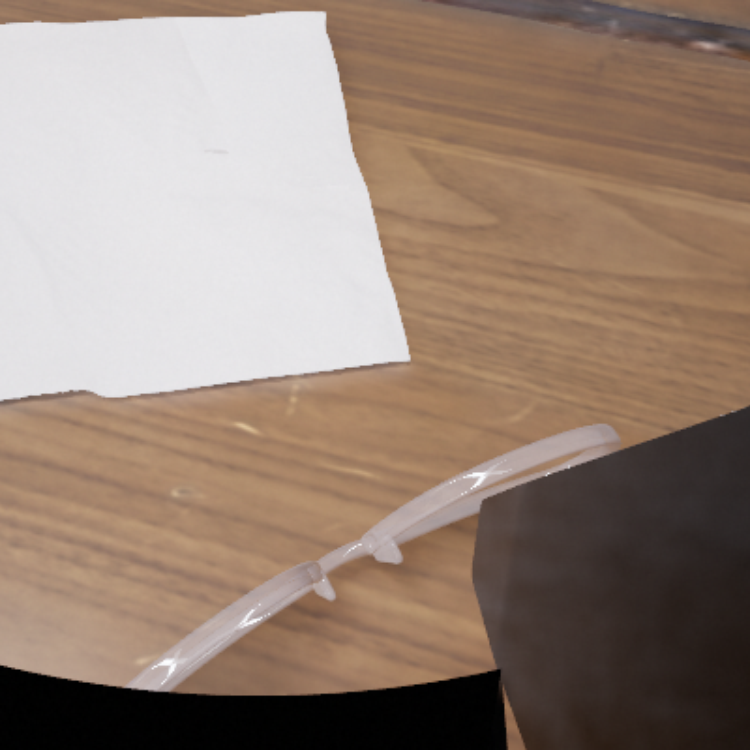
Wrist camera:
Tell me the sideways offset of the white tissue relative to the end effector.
left: 3.2 centimetres
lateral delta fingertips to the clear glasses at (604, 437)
right: 7.5 centimetres
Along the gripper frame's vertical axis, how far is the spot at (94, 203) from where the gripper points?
down: 3.2 centimetres
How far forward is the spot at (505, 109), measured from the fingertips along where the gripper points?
22.9 centimetres
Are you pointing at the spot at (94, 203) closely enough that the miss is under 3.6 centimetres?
nope
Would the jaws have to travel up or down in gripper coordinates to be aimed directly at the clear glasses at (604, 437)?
down
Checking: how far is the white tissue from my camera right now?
31.1 centimetres
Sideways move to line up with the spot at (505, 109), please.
right: 8.3 centimetres
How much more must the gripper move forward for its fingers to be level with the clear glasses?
8.0 centimetres
